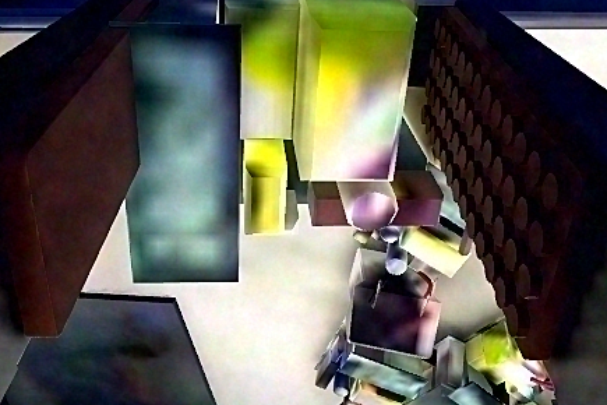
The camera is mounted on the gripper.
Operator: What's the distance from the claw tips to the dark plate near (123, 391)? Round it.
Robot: about 37cm
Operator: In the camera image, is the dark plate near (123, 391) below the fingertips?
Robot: yes
